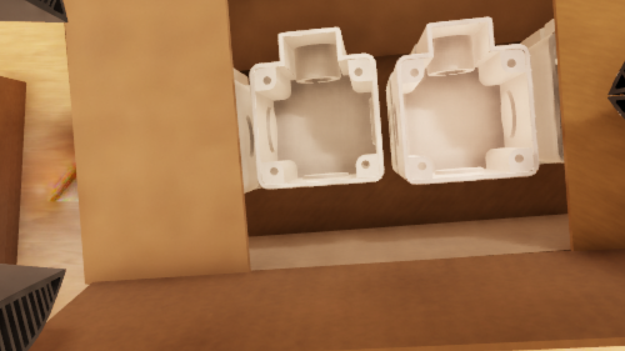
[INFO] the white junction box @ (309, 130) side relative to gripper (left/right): right
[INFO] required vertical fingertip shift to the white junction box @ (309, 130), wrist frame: up by 9 mm
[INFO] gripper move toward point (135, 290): right by 5 mm / down by 58 mm / forward by 62 mm
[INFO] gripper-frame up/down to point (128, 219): down by 31 mm
